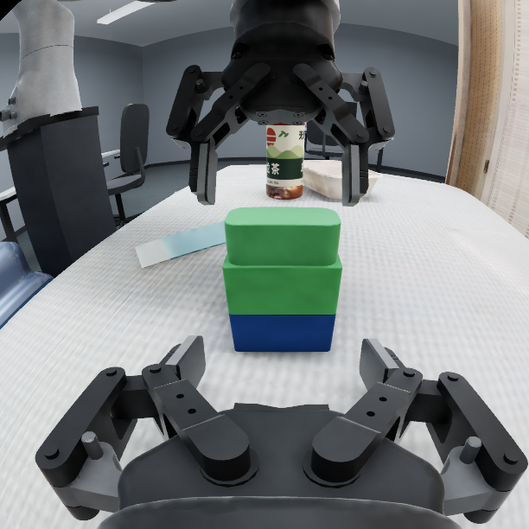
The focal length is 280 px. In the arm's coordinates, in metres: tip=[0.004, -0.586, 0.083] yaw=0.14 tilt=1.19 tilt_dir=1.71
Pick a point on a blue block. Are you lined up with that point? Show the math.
Blue block: at (291, 340)
Where the gripper would land if lowered vertically: (282, 374)
Offset right in the image ≈ 0.005 m
Offset up in the image ≈ 0.019 m
Image right, in the arm's axes = (cos(yaw), sin(yaw)) = (cos(0.14), sin(0.14)) = (0.990, 0.140)
Image up, in the arm's axes = (-sin(yaw), cos(yaw)) = (-0.140, 0.990)
Move = offset right × image right + offset up × image up = 0.005 × (0.990, 0.140) + 0.019 × (-0.140, 0.990) = (0.002, 0.020) m
New position = tip + move = (0.004, -0.586) + (0.002, 0.020) = (0.006, -0.566) m
Distance to move = √(0.002² + 0.020²) = 0.02010 m
Lined up (within 0.02 m)? 0.02010 ≥ 0.02, so no
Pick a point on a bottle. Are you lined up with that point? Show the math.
Bottle: at (291, 159)
Where the gripper would land if lowered vertically: (282, 374)
Offset right in the image ≈ 0.008 m
Offset up in the image ≈ 0.358 m
Image right, in the arm's axes = (cos(yaw), sin(yaw)) = (cos(0.14), sin(0.14)) = (0.990, 0.140)
Image up, in the arm's axes = (-sin(yaw), cos(yaw)) = (-0.140, 0.990)
Move = offset right × image right + offset up × image up = 0.008 × (0.990, 0.140) + 0.358 × (-0.140, 0.990) = (-0.042, 0.356) m
New position = tip + move = (0.004, -0.586) + (-0.042, 0.356) = (-0.038, -0.230) m
Distance to move = √((-0.042)² + 0.356²) = 0.358 m
Lined up (within 0.02 m)? 0.358 ≥ 0.02, so no
